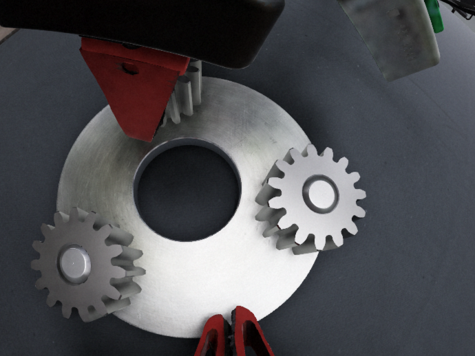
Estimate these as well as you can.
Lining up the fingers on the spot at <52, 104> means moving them 12.2 cm to the left and 9.6 cm up.
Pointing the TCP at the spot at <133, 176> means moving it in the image up.
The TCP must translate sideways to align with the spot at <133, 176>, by 4.6 cm to the left.
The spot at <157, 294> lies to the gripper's left.
